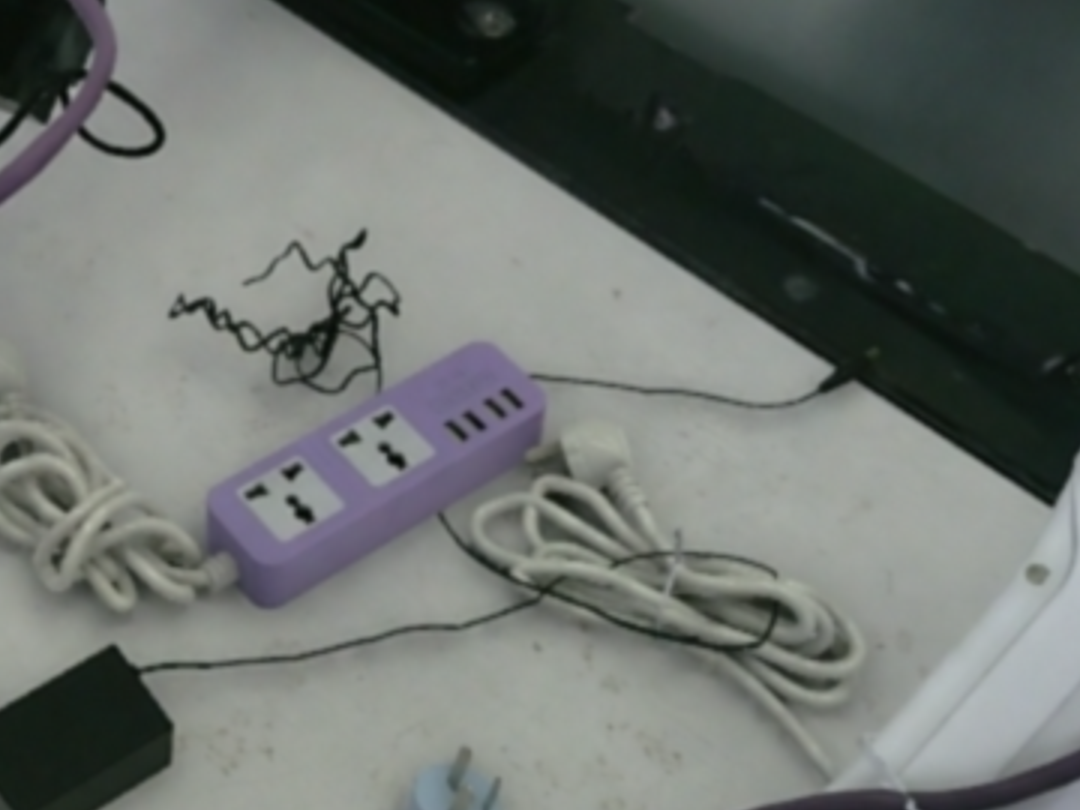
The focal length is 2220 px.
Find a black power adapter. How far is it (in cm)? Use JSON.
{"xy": [97, 754], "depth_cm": 84.6}
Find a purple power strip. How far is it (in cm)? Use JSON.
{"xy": [445, 403], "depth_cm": 97.7}
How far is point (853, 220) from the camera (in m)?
1.113
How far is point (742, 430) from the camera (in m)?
1.014
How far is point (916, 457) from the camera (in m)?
1.004
